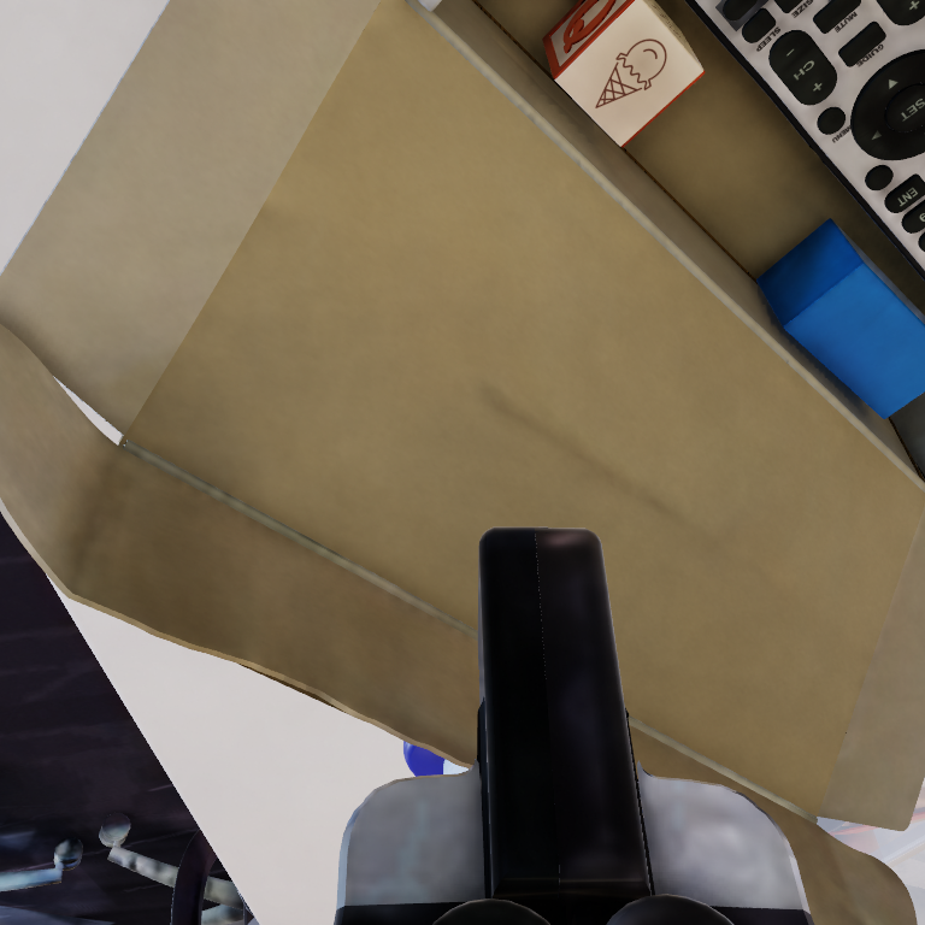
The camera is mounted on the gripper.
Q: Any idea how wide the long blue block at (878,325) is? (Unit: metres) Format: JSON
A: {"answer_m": 0.034}
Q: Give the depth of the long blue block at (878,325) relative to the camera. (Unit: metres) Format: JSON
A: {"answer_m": 0.294}
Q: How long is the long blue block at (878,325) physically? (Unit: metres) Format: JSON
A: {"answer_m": 0.065}
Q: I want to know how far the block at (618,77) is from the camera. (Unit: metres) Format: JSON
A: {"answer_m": 0.240}
